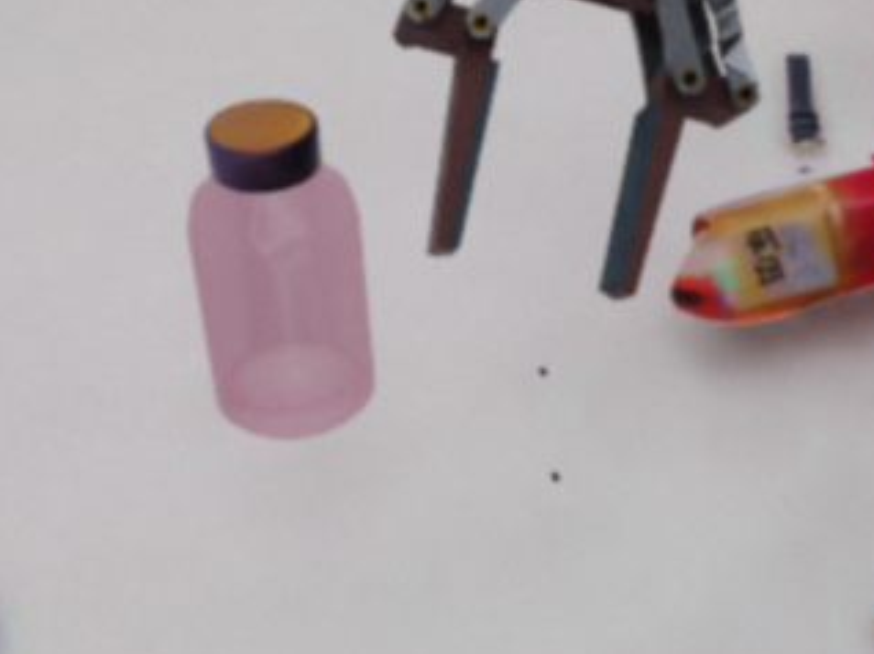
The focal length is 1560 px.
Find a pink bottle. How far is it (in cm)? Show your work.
Location: (292, 353)
Opposite edges: (201, 311), (368, 295)
Span in the image = √((368 − 201)² + (311 − 295)²) = 168 px
Real span ≈ 9.4 cm
Depth = focal length × real span ÷ span in the image = 1560 × 9.4 ÷ 168 = 87.3 cm
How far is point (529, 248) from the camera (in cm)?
107.2
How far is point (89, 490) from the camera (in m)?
0.878
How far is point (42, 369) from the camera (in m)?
0.971
